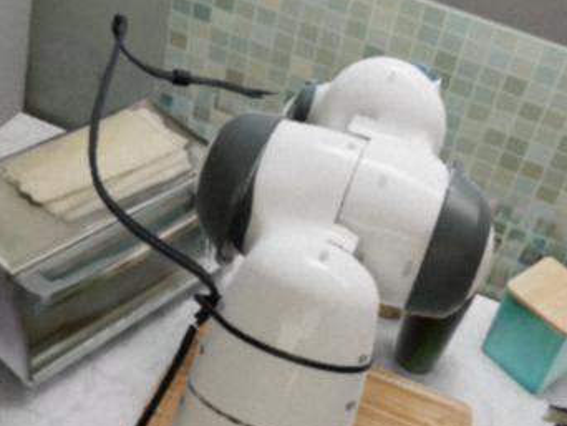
Say whether the teal canister at x=524, y=343 is located less than 200 centimetres from the camera that shot this. Reply YES or NO.
YES
Could you tell me how far apart the teal canister at x=524, y=343 and point x=155, y=347 really are? Give it in cm.
53.9 centimetres
From this vantage point, how far off is point x=423, y=196? Give it in cm.
57.4 centimetres
distance camera point x=262, y=272
Give it in cm.
51.5 centimetres
